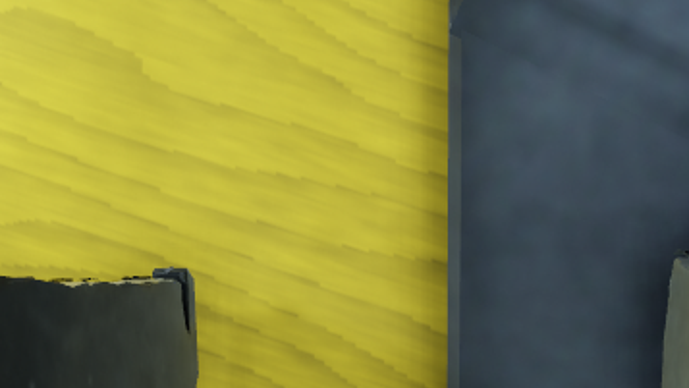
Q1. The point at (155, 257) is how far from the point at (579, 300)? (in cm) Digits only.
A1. 3.8

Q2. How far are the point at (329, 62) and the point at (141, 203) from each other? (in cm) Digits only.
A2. 2.1

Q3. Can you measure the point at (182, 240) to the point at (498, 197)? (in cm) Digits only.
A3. 3.0

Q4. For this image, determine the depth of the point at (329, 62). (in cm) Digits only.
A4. 9.1

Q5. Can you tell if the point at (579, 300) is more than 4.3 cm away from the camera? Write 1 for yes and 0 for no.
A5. 1

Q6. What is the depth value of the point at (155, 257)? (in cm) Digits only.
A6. 9.6

